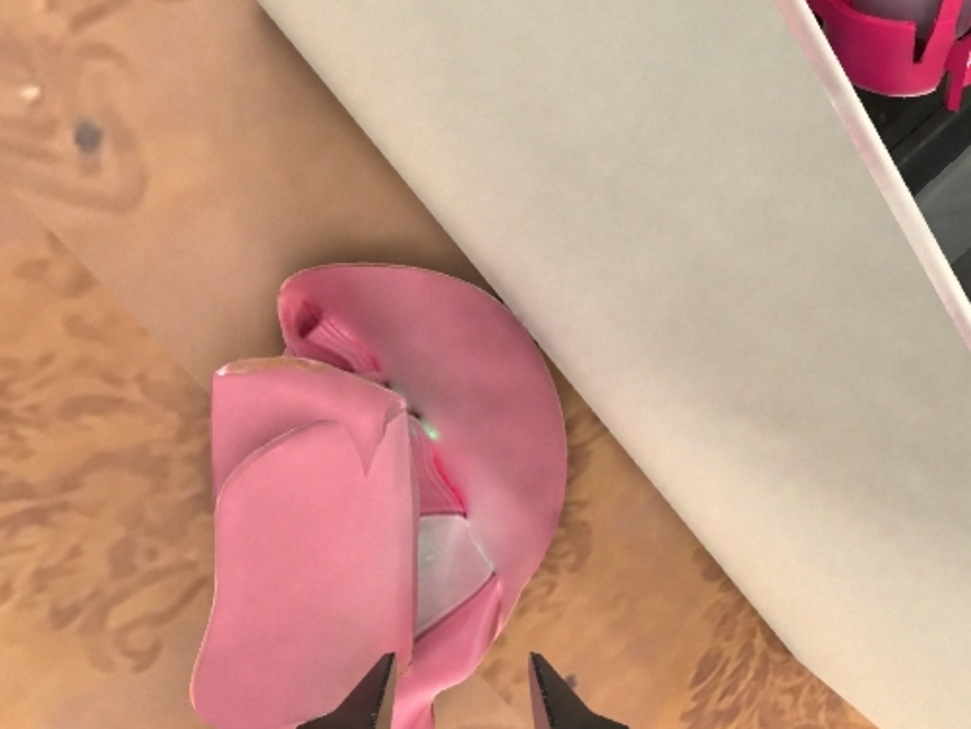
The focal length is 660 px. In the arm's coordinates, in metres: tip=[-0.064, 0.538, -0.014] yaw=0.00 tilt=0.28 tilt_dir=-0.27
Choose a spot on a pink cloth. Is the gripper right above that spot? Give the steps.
Pink cloth: pixel (362, 422)
Where the gripper would land: (409, 536)
Error right in the picture: about -0.015 m
Error up in the picture: about 0.040 m
Picture right, in the arm's axes = (cos(yaw), sin(yaw)) = (cos(0.00), sin(0.00)) = (1.000, 0.000)
Picture up, in the arm's axes = (-sin(yaw), cos(yaw)) = (0.000, 1.000)
Move = error right * picture right + error up * picture up = -0.015 * (1.000, 0.000) + 0.040 * (0.000, 1.000) = (-0.015, 0.040) m
Target = tip + move = (-0.064, 0.538) + (-0.015, 0.040) = (-0.079, 0.578) m
Length of the move = sqrt((-0.015)^2 + 0.040^2) = 0.043 m
Lined up (within 0.02 m)? 0.043 >= 0.02, so no
